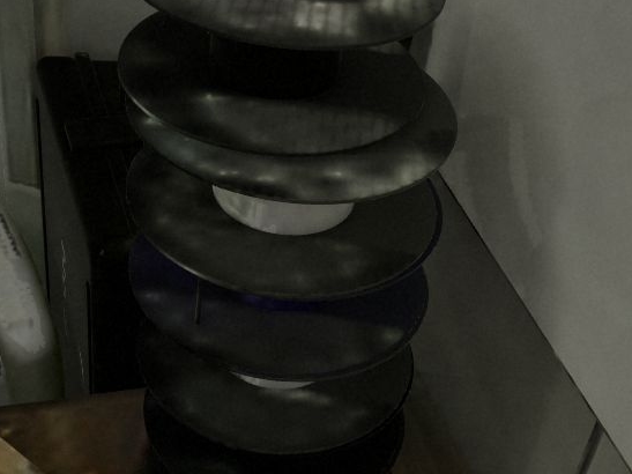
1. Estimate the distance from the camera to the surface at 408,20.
Approximately 59.9 cm.
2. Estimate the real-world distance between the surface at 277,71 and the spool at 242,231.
Approximately 10.3 cm.
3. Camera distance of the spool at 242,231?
Approximately 65.9 cm.
